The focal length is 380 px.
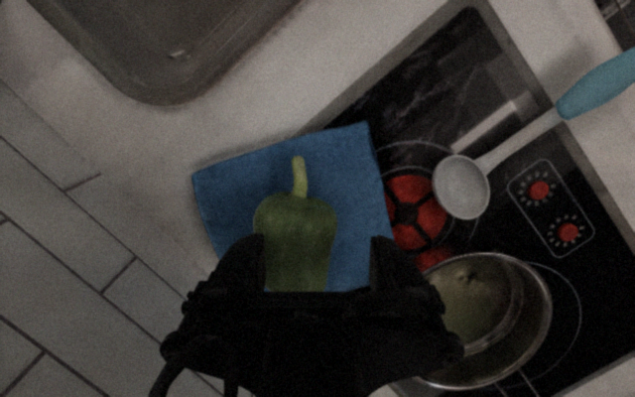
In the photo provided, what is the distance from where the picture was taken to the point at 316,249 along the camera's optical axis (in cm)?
19.5

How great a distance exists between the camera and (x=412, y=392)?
0.940ft

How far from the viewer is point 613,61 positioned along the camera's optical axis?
188 mm

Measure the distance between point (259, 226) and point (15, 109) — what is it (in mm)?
153

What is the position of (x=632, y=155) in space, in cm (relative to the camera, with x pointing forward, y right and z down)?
(23.0, 19.1, -2.6)

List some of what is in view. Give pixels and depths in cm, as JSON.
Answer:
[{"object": "scoop", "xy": [457, 192], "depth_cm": 23.0}]

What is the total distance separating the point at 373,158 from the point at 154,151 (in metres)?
0.132

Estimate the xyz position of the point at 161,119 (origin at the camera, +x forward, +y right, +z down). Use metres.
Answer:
(0.224, -0.092, -0.047)

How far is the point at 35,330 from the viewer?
145mm

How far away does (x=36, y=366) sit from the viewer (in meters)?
0.137

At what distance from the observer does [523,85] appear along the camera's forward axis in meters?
0.213

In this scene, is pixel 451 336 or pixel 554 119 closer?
pixel 451 336

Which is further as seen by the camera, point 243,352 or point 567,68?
point 567,68

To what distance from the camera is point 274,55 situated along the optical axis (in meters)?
0.212

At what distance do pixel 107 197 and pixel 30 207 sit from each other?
50 mm

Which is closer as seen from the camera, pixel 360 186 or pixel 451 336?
pixel 451 336

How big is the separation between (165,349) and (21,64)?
7.57 inches

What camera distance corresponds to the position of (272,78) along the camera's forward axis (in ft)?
0.711
